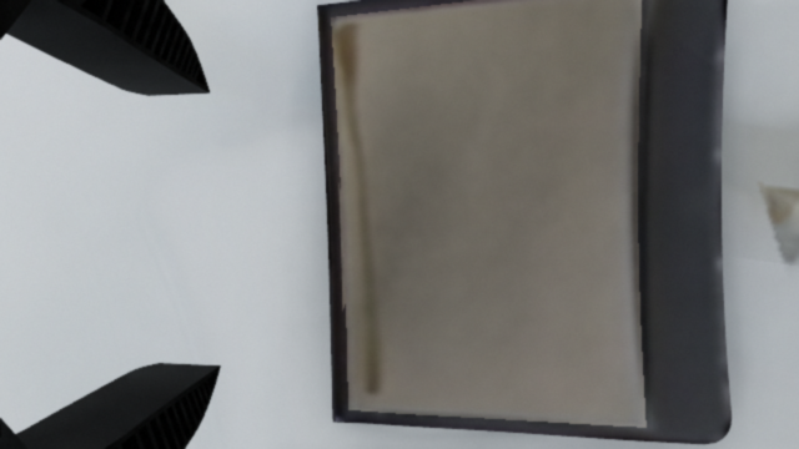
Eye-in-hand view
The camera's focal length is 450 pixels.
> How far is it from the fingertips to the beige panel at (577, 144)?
Roughly 0.150m.
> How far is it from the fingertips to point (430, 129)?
Roughly 0.096m.
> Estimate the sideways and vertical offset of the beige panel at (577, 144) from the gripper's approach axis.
Right by 0.144m, up by 0.034m.
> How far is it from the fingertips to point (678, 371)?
Roughly 0.196m.
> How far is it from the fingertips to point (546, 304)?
Roughly 0.139m.
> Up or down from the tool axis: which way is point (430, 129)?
Up.
